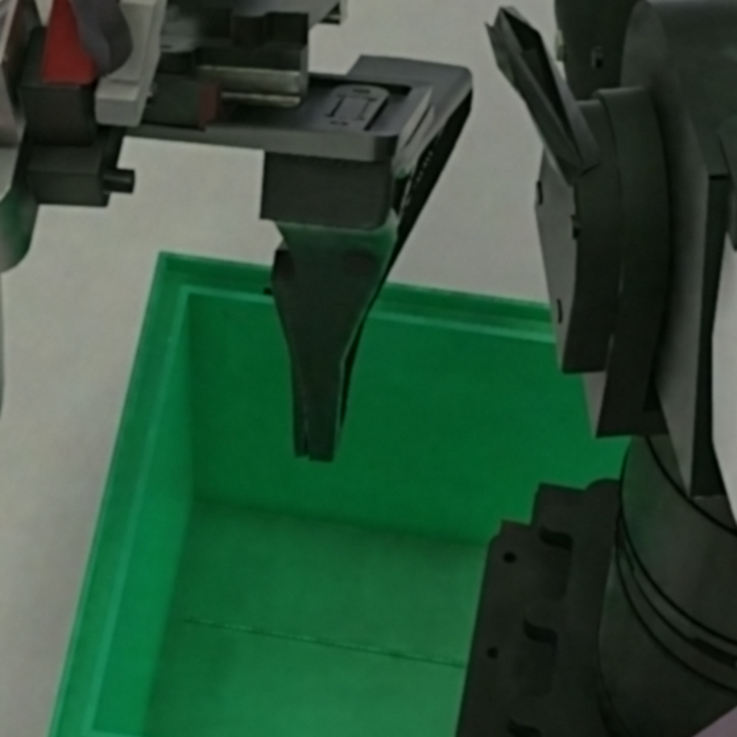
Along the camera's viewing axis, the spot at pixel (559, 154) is 58.9 centimeters out.
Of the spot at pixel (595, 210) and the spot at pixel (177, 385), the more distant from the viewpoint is the spot at pixel (177, 385).
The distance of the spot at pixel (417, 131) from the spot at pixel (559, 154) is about 14.1 centimeters.
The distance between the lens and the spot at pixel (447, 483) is 89.3 centimeters.
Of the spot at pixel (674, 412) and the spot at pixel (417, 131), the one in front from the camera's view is the spot at pixel (674, 412).
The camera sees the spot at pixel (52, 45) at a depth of 64.0 centimeters.
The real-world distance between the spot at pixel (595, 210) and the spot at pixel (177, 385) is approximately 28.1 centimeters.
